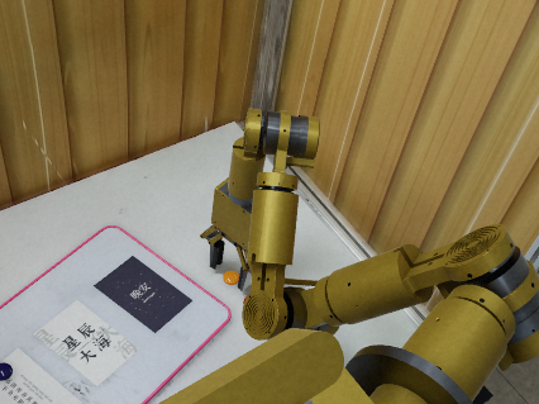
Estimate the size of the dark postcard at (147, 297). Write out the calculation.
Actual size: about 14.3 cm
Edges: (113, 271), (174, 317)
Size in the image = sqrt((174 - 113)^2 + (317 - 271)^2) = 76 px
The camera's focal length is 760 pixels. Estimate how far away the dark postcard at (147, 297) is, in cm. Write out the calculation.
Depth = focal length * actual size / size in the image = 760 * 14.3 / 76 = 143.0 cm
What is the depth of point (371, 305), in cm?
102.6
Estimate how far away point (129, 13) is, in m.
1.25
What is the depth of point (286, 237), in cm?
108.2
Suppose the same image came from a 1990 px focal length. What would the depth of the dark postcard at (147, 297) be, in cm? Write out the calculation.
Depth = focal length * actual size / size in the image = 1990 * 14.3 / 76 = 374.4 cm
